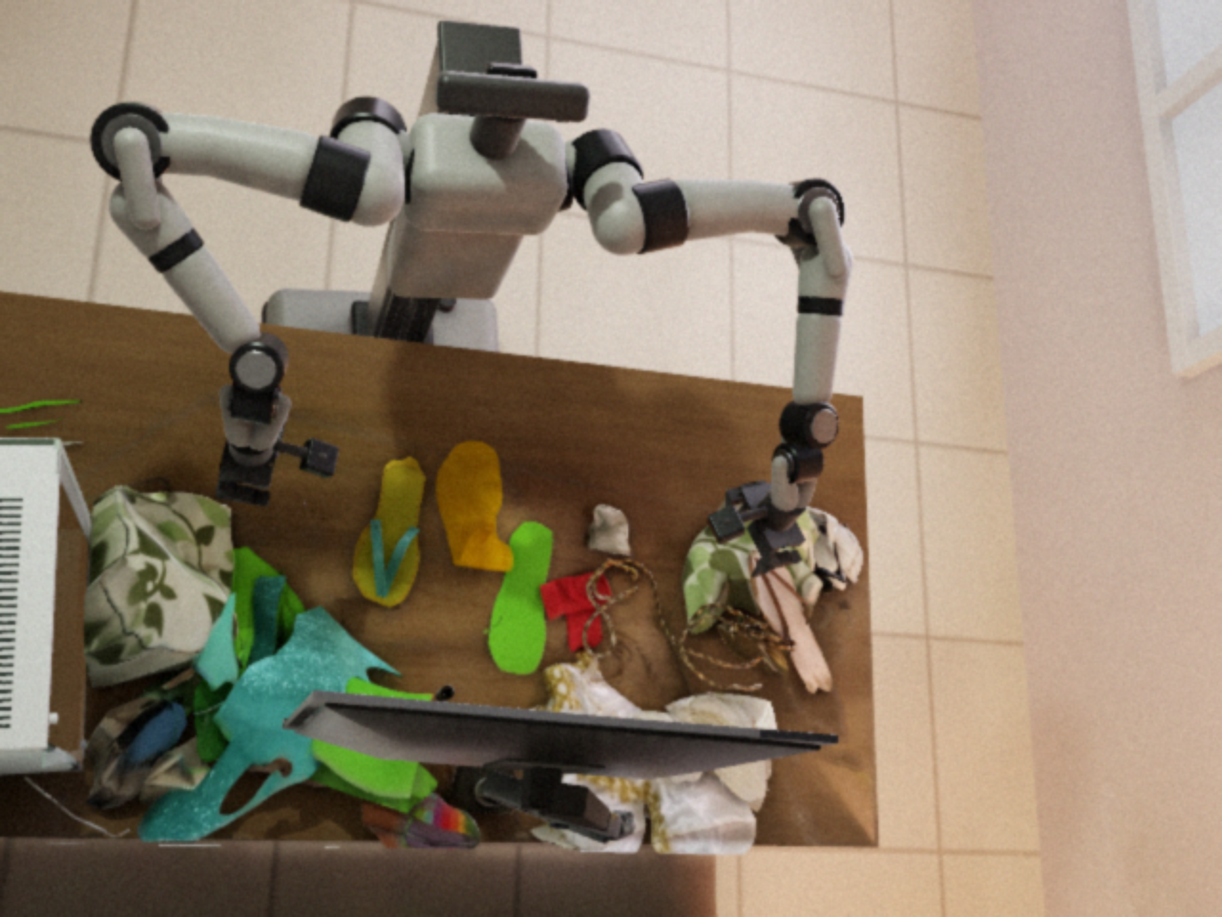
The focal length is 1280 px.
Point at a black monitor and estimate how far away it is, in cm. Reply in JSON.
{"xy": [648, 744], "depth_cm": 131.8}
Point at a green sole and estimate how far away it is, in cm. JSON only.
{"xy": [526, 579], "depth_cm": 196.9}
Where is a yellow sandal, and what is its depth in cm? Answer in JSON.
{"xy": [398, 545], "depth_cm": 189.1}
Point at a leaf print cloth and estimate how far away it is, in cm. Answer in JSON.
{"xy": [142, 593], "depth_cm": 164.6}
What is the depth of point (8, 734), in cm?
133.4
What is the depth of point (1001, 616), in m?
3.051
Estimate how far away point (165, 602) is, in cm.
167.0
